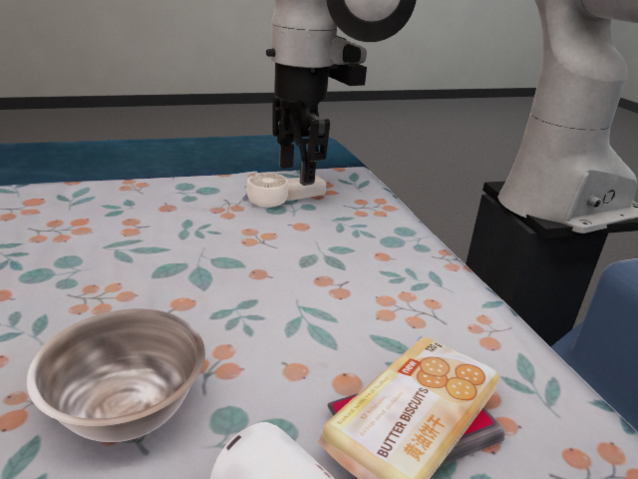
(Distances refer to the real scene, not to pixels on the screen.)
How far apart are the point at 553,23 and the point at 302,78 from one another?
1.140ft

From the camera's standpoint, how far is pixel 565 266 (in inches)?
32.18

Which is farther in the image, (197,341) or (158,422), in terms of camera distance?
(197,341)

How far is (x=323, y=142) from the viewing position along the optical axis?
2.369ft

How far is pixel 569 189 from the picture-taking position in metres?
0.749

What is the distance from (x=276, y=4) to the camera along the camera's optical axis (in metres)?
0.678

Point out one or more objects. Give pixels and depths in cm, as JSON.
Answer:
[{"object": "yellow biscuit package", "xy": [453, 392], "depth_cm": 42.0}, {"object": "silver metal bowl", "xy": [151, 348], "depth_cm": 47.2}, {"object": "white handheld fan", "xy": [276, 190], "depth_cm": 76.5}]

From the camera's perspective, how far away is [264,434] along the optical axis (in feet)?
1.136

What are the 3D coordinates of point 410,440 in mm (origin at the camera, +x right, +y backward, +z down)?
(65, -376, 144)

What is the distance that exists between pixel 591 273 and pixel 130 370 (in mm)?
713

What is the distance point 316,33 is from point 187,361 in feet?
1.450

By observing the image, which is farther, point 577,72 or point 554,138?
point 554,138

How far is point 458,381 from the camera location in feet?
1.415

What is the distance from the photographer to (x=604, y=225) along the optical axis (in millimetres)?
772

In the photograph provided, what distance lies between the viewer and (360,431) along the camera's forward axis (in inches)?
14.99

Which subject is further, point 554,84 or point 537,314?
point 537,314

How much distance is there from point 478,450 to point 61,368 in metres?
0.344

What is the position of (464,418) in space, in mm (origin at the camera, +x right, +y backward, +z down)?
(111, -401, 137)
